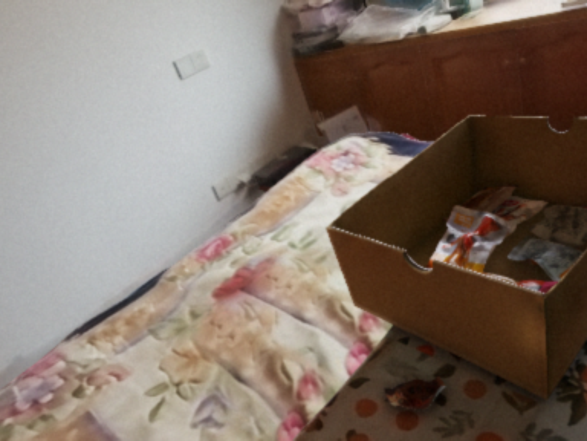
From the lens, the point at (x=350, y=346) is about 88.3 centimetres away.
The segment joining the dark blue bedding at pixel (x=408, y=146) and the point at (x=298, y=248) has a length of 60.8 centimetres.
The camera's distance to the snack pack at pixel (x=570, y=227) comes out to 54.4 centimetres.
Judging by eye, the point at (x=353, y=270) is 51.4 centimetres from the camera.
